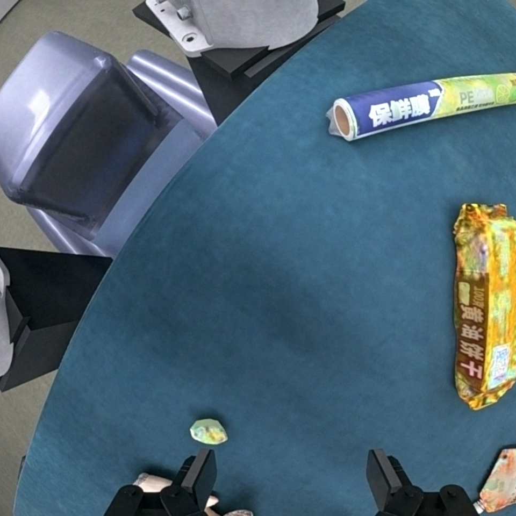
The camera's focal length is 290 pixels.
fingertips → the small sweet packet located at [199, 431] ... 100 mm
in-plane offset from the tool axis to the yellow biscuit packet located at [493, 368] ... 170 mm right, then 24 mm up
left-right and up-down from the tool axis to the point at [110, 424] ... 184 mm left, then 50 mm down
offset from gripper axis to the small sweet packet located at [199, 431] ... 75 mm left, then 23 mm down
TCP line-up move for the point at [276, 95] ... 14 mm left, then 270 mm up
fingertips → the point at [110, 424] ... 210 mm
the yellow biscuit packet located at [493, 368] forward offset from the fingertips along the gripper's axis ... 52 mm
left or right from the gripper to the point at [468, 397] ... right
